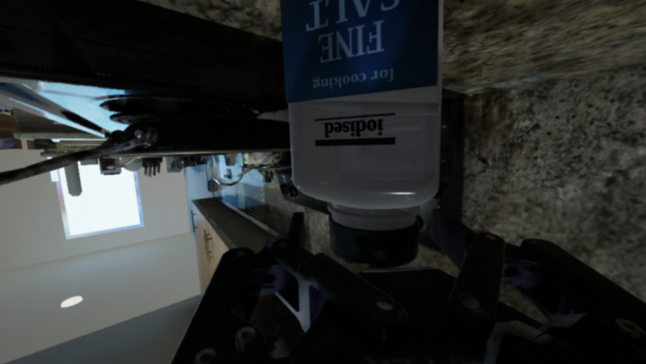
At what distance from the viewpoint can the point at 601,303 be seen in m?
0.07

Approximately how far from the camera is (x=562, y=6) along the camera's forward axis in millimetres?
177

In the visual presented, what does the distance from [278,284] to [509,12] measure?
26.5 cm

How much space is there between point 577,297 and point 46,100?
416 mm

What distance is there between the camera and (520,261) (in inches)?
4.05

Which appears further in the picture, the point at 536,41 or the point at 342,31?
the point at 536,41

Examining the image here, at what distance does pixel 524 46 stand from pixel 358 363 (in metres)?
0.34

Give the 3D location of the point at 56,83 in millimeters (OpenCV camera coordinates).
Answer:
(-177, -65, 154)

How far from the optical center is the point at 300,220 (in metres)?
0.14

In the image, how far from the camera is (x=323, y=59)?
4.12 inches

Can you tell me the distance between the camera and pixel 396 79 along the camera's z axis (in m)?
0.09

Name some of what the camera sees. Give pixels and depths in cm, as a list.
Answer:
- frying pan (247,131): 25.4 cm

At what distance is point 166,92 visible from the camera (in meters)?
0.18

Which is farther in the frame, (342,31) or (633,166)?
(633,166)

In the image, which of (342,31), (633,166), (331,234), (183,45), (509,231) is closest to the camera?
(342,31)

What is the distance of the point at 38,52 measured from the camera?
14.1 cm

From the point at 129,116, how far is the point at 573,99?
24.52 inches

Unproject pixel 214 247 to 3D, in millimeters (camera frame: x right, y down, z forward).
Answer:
(-716, 430, 1515)
